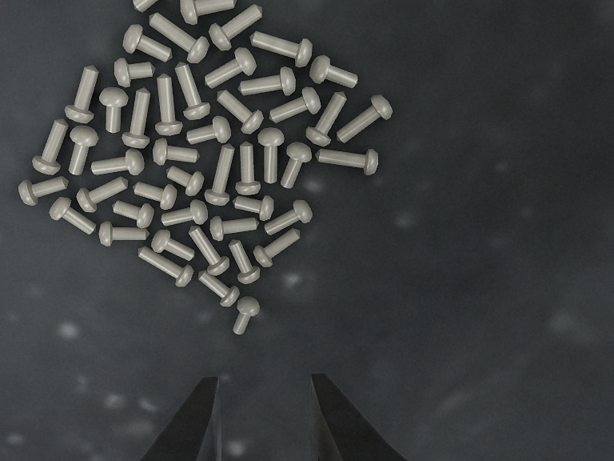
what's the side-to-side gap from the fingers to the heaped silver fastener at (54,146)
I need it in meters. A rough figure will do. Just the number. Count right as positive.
-0.04

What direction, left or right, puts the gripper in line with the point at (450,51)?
right

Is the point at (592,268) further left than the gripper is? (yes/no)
no

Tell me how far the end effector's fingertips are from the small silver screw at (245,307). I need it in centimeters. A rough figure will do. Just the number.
2

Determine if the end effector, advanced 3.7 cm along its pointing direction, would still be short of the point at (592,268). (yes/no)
no

